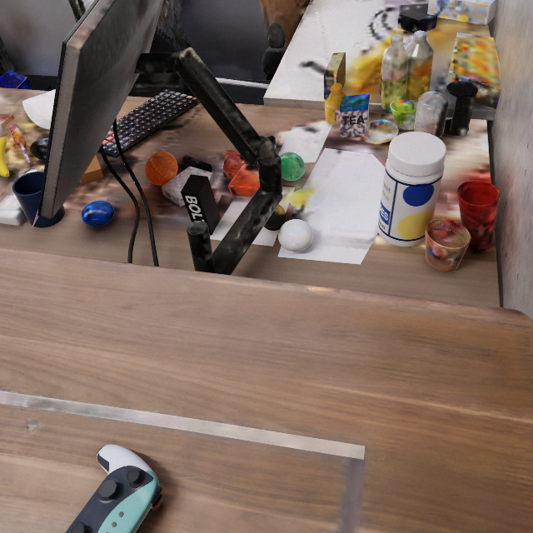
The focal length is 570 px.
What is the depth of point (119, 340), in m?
0.831
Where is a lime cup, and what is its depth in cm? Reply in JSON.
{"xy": [399, 107], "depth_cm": 143.8}
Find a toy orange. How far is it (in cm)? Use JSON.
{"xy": [159, 166], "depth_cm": 129.0}
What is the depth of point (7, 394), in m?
0.780
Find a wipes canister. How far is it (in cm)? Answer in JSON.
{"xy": [422, 170], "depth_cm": 101.5}
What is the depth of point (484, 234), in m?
1.093
